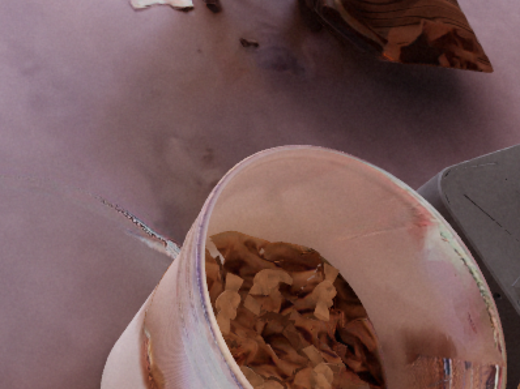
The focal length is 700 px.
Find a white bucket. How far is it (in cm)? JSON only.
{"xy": [422, 291], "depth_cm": 70.4}
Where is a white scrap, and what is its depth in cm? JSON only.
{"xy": [144, 1], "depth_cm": 122.6}
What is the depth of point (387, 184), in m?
0.68
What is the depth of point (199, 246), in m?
0.55
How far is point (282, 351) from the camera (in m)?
0.72
